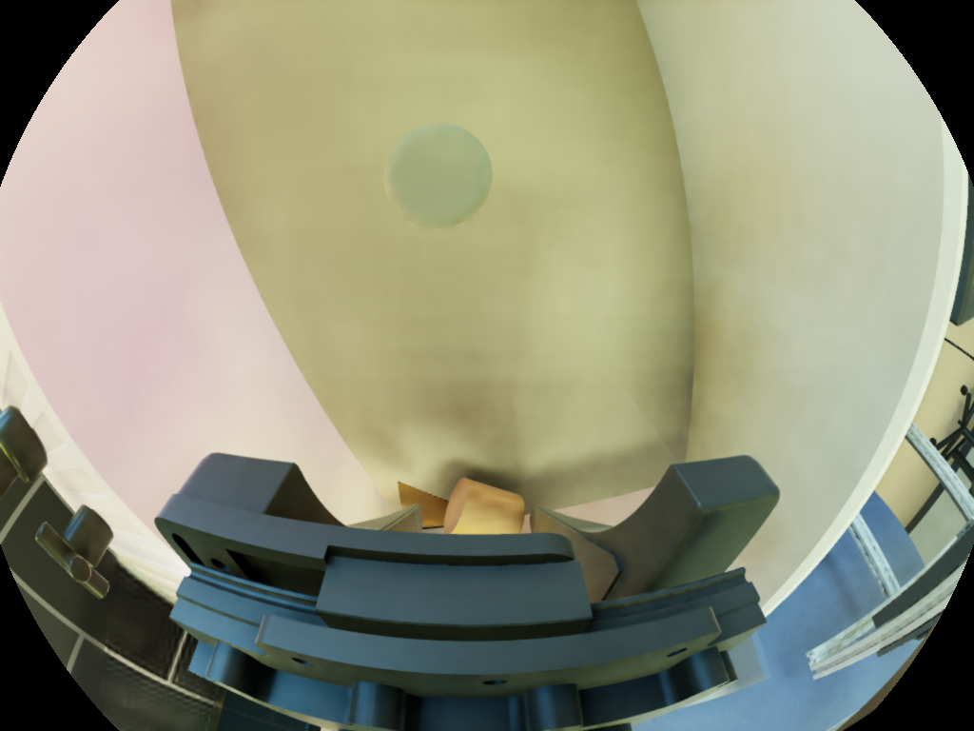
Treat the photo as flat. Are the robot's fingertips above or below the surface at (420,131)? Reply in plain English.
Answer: In the photo, the robot's fingertips are below the surface at (420,131).
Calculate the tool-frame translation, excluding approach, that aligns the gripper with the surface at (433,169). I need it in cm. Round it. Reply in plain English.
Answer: It's 1 centimetre left and 14 centimetres up.
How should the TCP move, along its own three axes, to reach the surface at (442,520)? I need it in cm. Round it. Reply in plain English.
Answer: The fingertips will meet the surface at (442,520) after a gripper-frame move of 2 centimetres left, 4 centimetres down and 2 centimetres forward.
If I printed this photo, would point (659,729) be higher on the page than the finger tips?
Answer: No.
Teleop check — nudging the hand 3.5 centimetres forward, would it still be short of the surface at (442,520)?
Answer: No
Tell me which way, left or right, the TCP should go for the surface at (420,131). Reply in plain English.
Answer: My answer: left.
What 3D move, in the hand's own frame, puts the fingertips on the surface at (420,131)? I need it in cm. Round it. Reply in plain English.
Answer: Move 1 centimetre left, 15 centimetres up and 1 centimetre forward.
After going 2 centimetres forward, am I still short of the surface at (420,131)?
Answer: No
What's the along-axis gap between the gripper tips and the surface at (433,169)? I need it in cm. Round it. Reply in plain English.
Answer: 1 centimetre or so.
